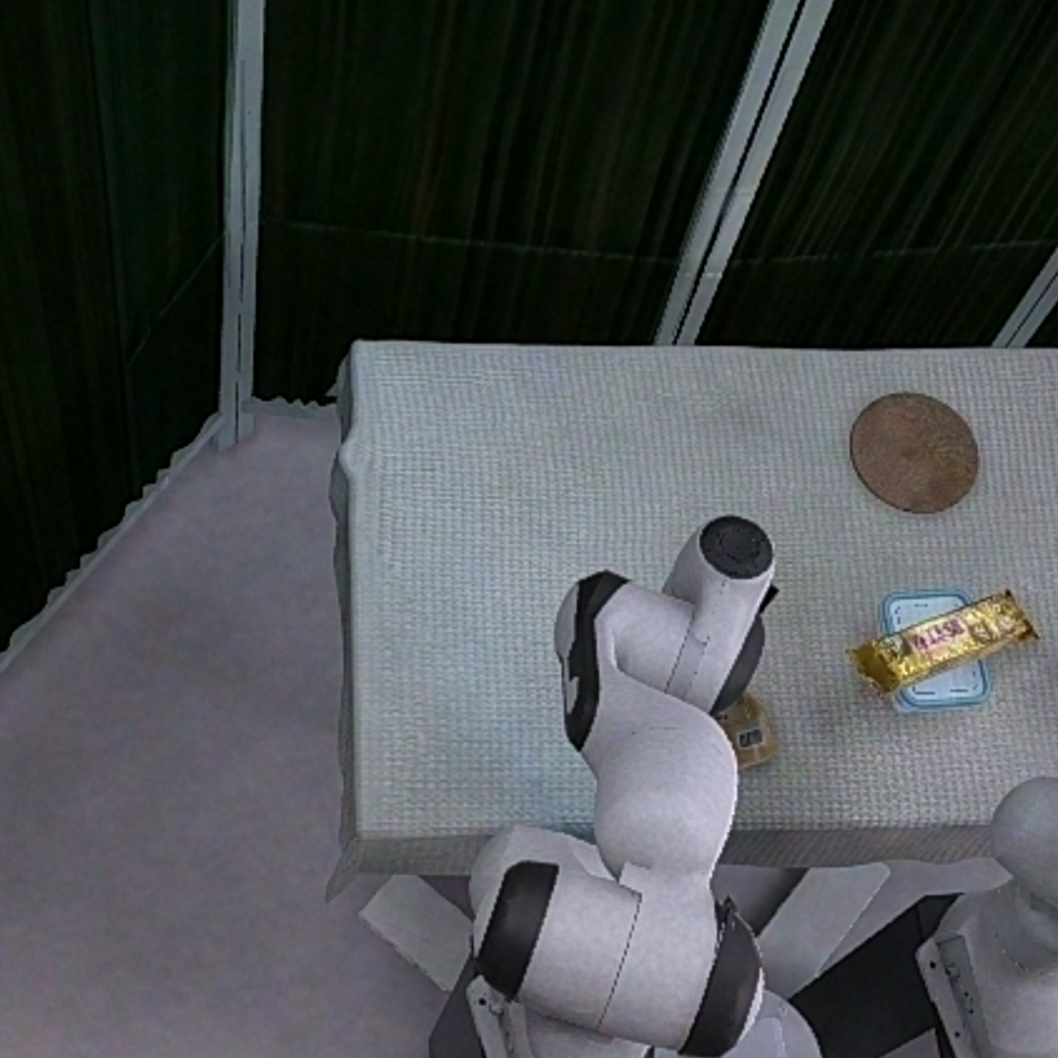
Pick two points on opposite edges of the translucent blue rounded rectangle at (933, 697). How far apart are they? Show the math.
Physical size ≈ 11.1 cm
Edge pixels: (903, 709), (990, 677)
Apparent size = √((990 − 903)² + (709 − 677)²) = 93 px
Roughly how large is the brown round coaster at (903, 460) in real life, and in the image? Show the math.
Physical size ≈ 16.4 cm
Edge pixels: (855, 423), (975, 483)
Apparent size = √((975 − 855)² + (483 − 423)²) = 134 px
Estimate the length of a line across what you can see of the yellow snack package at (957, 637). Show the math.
Physical size ≈ 20.5 cm
Edge pixels: (860, 675), (1022, 613)
Apparent size = √((1022 − 860)² + (675 − 613)²) = 173 px
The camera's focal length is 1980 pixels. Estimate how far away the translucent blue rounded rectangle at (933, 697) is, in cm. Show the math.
Depth = focal length × physical size / apparent size = 1980 × 11.1 / 93 = 236.3 cm
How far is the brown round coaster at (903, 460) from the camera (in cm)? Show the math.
Depth = focal length × physical size / apparent size = 1980 × 16.4 / 134 = 242.3 cm
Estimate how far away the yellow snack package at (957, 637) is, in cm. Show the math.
Depth = focal length × physical size / apparent size = 1980 × 20.5 / 173 = 234.6 cm
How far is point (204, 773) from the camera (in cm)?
289.5
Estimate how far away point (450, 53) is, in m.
2.24
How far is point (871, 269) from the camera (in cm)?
270.5
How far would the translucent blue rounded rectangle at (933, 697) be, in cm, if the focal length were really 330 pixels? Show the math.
Depth = focal length × physical size / apparent size = 330 × 11.1 / 93 = 39.4 cm
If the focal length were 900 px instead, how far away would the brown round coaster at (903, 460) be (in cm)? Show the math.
Depth = focal length × physical size / apparent size = 900 × 16.4 / 134 = 110.1 cm
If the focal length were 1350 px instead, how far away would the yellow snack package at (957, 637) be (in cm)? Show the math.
Depth = focal length × physical size / apparent size = 1350 × 20.5 / 173 = 160.0 cm
